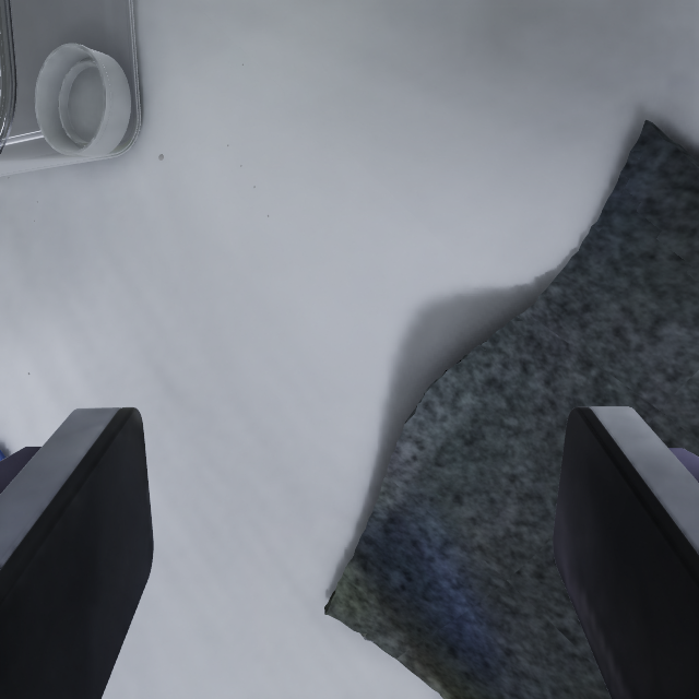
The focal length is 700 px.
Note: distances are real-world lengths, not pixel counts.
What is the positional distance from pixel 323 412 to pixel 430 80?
86 millimetres

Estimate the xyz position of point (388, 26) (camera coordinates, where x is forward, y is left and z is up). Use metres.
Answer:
(0.163, -0.009, 0.075)

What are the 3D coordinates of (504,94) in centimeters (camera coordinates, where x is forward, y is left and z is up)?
(15.2, -3.3, 5.5)

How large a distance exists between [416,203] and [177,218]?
76mm

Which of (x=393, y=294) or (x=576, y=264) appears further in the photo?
(x=393, y=294)

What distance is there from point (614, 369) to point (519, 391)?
0.064 feet

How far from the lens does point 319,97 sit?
0.174m

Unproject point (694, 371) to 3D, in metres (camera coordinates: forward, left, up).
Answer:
(0.137, -0.068, -0.004)

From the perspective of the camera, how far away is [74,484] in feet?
0.200

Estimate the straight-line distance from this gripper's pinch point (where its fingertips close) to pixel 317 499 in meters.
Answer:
0.109

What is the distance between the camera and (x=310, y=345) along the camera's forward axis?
185mm

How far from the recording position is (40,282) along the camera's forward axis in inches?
9.31

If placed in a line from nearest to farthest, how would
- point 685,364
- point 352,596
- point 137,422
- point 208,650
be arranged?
1. point 137,422
2. point 685,364
3. point 352,596
4. point 208,650

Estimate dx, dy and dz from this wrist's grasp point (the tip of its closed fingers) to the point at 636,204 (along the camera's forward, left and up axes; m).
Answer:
(0.053, -0.056, 0.043)

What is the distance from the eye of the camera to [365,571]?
180mm

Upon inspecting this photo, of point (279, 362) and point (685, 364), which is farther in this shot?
point (279, 362)

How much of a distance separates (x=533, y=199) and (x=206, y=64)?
0.098 m

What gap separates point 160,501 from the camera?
221 millimetres

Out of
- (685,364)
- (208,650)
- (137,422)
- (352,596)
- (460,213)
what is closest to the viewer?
(137,422)

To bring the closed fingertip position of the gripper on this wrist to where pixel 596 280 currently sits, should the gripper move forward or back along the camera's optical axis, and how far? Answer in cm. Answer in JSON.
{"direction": "forward", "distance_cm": 6.0}

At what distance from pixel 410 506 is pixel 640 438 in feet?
0.329

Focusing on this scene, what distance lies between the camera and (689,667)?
51 mm

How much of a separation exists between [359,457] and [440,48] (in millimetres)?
100

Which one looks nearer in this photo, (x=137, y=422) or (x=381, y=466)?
(x=137, y=422)

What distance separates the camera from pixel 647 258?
0.455 feet

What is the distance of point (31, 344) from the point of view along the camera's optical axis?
0.798 ft

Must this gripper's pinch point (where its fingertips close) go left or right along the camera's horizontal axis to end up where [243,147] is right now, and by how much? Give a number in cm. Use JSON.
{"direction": "left", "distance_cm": 2.9}
